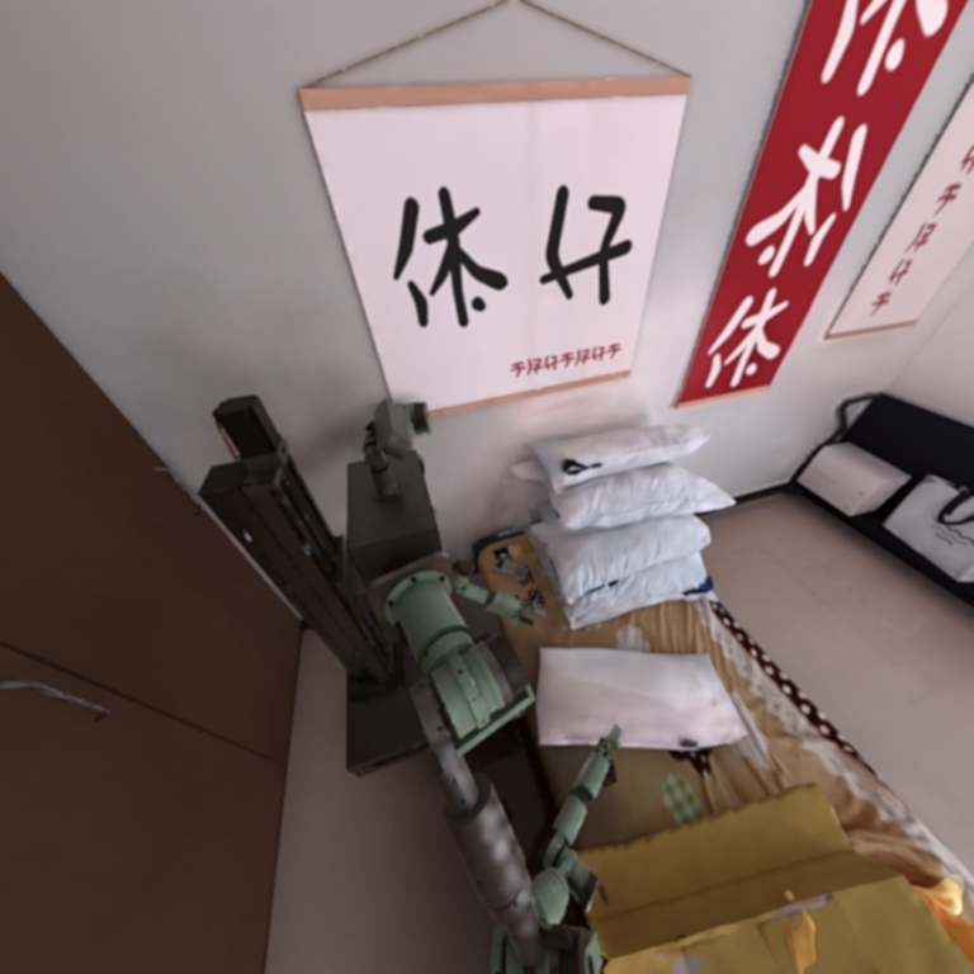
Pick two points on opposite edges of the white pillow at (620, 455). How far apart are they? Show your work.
Physical span ~ 60.4 cm
Endpoints: (545, 468), (703, 443)
Span in the image = sqrt((703 - 545)**2 + (468 - 443)**2) = 160 px
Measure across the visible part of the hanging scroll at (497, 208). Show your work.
Physical span ~ 90.2 cm
Endpoints: (348, 254), (674, 155)
Span in the image = sqrt((674 - 348)**2 + (254 - 155)**2) = 341 px
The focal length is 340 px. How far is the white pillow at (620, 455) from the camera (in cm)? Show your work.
Depth = focal length * physical span / span in the image = 340 * 60.4 / 160 = 128.3 cm
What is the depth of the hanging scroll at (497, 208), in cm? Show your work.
Depth = focal length * physical span / span in the image = 340 * 90.2 / 341 = 89.9 cm
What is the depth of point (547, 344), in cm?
113.5
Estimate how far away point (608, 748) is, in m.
1.092
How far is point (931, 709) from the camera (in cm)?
135.6
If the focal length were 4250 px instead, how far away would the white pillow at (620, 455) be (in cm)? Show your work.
Depth = focal length * physical span / span in the image = 4250 * 60.4 / 160 = 1604.4 cm
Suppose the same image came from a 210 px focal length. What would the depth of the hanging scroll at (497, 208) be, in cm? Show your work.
Depth = focal length * physical span / span in the image = 210 * 90.2 / 341 = 55.5 cm
